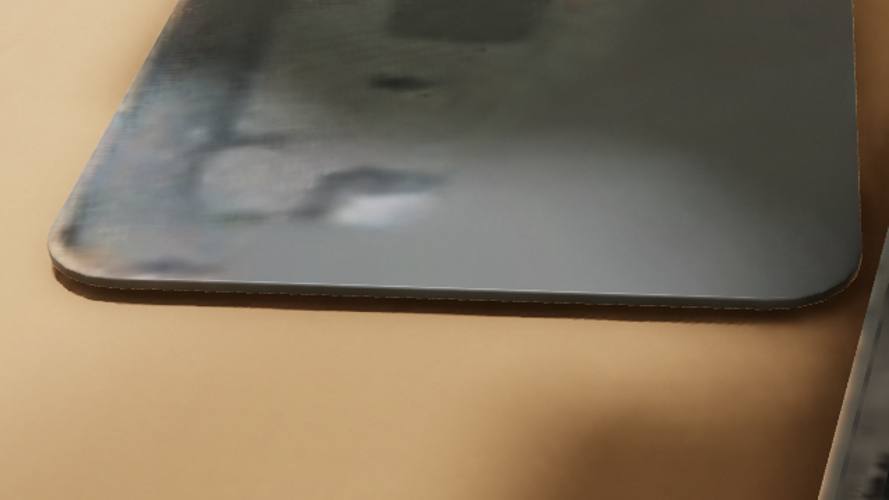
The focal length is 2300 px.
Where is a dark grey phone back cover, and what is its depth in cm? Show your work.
Location: (481, 20)
Endpoints: (175, 4), (852, 4)
Span in the image = 852 − 175 = 677 px
Physical span ≈ 7.2 cm
Distance = focal length × physical span / span in the image = 2300 × 7.2 / 677 = 24.5 cm
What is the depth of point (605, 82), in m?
0.228
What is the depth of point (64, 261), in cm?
20.2
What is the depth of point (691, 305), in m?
0.194
